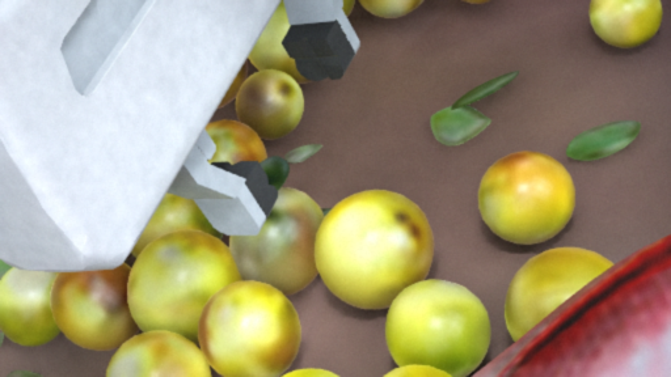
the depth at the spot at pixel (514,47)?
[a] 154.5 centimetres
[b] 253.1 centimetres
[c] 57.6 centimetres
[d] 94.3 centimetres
[c]
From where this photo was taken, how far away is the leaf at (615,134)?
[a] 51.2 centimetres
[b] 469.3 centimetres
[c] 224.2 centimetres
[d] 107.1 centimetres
[a]
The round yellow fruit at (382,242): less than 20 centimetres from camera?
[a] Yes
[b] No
[b]
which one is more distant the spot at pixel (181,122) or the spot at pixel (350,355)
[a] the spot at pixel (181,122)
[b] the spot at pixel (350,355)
[b]
